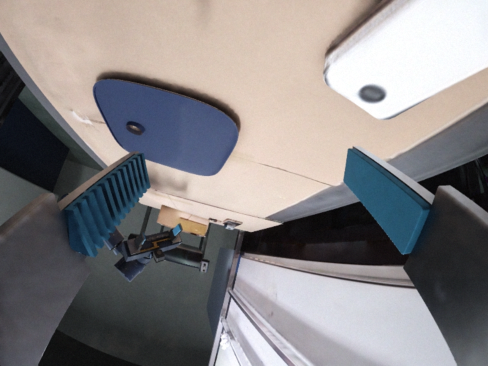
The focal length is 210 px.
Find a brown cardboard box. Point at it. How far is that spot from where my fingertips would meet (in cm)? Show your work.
Where the fingertips would meet: pixel (245, 165), depth ≈ 8.7 cm
Brown cardboard box: pixel (197, 224), depth ≈ 111.9 cm
Forward = object depth - fingertip depth = 111.9 - 8.7 = 103.2 cm
Right of the fingertips ≈ -24.8 cm
Down from the fingertips ≈ 23.1 cm
Straight-line distance = √(forward² + right² + down²) = √(103.2² + (-24.8)² + 23.1²) = 108.6 cm
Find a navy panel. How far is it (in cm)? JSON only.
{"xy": [180, 119], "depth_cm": 25.4}
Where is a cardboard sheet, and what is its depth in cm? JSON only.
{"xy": [157, 196], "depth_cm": 85.5}
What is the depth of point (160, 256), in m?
0.49
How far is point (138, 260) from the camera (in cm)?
61.2
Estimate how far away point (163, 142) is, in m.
0.33
